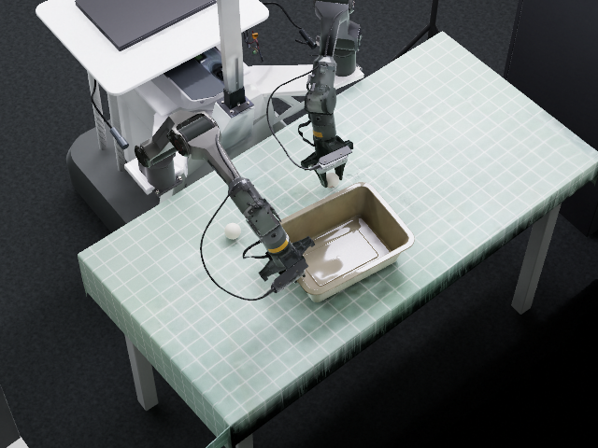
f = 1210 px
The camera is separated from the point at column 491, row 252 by 3.0 m.
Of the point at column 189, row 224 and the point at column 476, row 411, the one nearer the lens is the point at column 189, row 224.
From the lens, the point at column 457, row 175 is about 3.1 m away.
